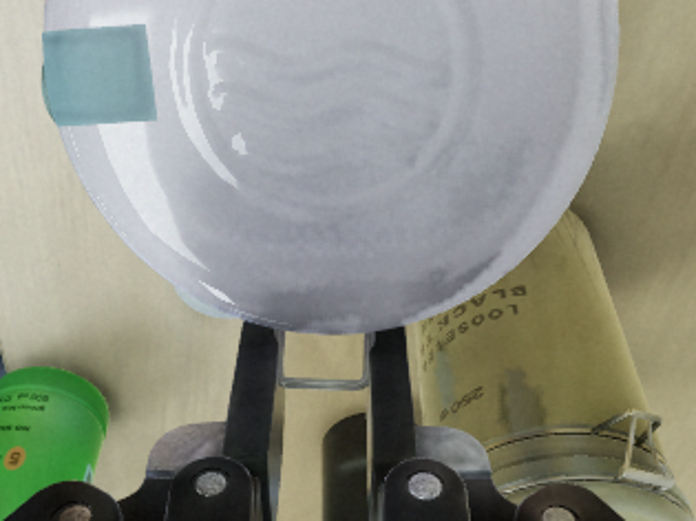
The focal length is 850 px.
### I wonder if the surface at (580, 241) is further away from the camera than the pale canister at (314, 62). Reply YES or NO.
YES

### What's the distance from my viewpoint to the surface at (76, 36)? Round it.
It's roughly 14 cm from the lens.

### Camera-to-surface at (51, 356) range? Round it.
45 cm from the camera.

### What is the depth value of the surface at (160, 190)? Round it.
Somewhere near 14 cm.

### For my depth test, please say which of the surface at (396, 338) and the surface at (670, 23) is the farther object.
The surface at (670, 23) lies farther out.

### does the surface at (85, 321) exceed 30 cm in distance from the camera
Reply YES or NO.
YES

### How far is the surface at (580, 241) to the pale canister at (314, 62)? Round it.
They're about 26 cm apart.

